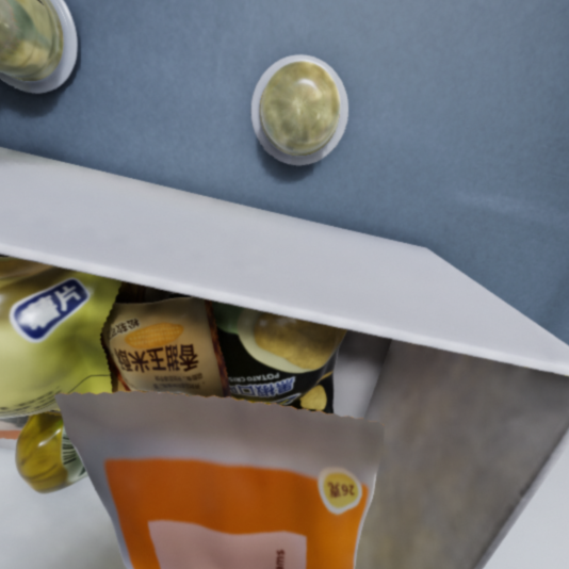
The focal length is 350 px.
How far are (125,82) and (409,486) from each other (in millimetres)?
235

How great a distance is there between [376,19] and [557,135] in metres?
0.11

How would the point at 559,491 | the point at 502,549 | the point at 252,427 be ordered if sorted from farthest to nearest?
the point at 559,491 > the point at 502,549 > the point at 252,427

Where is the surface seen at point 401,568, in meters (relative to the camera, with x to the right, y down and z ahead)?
(0.053, 0.129, 0.150)

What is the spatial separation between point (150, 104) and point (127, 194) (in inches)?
2.28

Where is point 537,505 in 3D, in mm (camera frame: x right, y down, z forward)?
(307, 269, 403)

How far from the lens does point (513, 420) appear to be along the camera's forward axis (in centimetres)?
10.7

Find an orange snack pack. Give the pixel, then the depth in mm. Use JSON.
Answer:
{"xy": [189, 529], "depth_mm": 82}

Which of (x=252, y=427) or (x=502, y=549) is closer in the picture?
(x=252, y=427)

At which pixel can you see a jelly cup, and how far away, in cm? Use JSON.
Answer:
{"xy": [299, 119], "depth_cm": 14.4}

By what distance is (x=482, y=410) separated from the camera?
0.401 feet

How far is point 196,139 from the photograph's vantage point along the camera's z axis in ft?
0.59

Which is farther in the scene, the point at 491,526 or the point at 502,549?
the point at 502,549

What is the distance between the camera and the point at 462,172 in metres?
0.18

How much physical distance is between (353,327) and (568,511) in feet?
1.75

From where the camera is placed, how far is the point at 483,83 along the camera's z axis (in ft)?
0.56

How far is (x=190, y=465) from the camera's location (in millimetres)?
83

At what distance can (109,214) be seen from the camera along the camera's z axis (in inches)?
4.39

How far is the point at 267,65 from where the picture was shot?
0.17 metres
